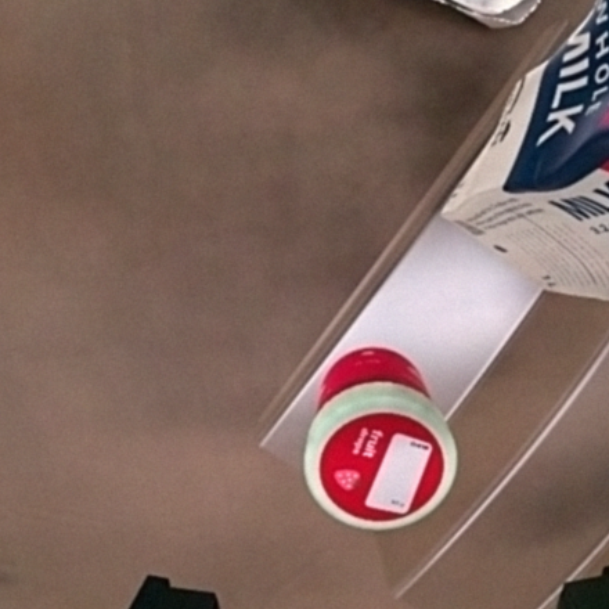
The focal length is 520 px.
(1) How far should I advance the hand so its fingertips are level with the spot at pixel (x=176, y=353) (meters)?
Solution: 0.190 m
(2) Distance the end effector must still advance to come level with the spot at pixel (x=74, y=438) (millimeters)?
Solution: 190 mm
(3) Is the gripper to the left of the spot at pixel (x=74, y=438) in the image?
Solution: no
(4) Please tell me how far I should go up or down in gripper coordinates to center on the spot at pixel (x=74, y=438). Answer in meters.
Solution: down: 0.057 m
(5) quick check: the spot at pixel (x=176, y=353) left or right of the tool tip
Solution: left
